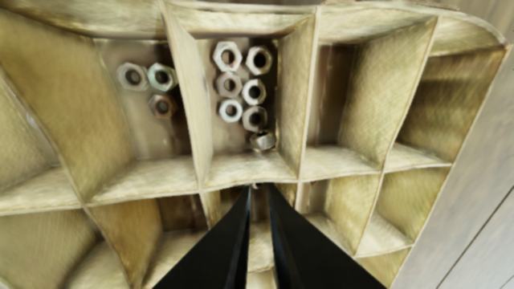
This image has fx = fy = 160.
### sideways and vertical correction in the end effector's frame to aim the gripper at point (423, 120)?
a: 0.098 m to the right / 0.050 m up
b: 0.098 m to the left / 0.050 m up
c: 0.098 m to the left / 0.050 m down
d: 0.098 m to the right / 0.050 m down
a

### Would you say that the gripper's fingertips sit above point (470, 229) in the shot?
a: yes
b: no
a

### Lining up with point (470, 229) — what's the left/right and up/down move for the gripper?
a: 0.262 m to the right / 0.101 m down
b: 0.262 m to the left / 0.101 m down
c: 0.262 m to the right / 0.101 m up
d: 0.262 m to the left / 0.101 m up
a

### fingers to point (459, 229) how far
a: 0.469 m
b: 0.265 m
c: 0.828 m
b

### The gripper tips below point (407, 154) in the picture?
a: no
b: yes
b

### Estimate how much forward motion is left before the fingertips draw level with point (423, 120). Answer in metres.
0.006 m

